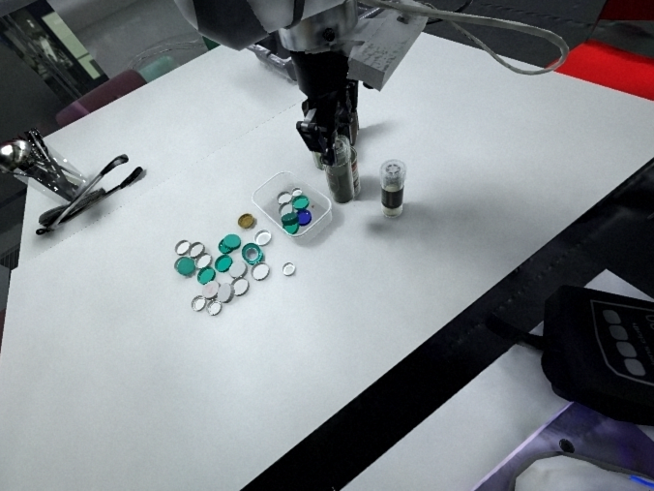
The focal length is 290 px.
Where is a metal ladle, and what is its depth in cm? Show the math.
Position in the image: (8, 163)
Endpoints: (8, 140), (16, 168)
Span in pixels = √((16 − 8)² + (168 − 140)²) = 29 px
Real span ≈ 6.9 cm
Distance = focal length × real span ÷ span in pixels = 290 × 6.9 ÷ 29 = 69.0 cm
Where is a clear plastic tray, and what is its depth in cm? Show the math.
Position in the image: (281, 180)
Endpoints: (275, 224), (311, 185)
Span in pixels = √((311 − 275)² + (224 − 185)²) = 53 px
Real span ≈ 12.5 cm
Distance = focal length × real span ÷ span in pixels = 290 × 12.5 ÷ 53 = 68.4 cm
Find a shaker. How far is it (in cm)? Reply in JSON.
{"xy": [344, 172], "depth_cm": 47.0}
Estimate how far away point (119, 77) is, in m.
1.42
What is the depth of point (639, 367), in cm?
32.2
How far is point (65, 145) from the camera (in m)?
1.18
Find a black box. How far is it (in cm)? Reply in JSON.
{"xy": [622, 368], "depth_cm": 32.5}
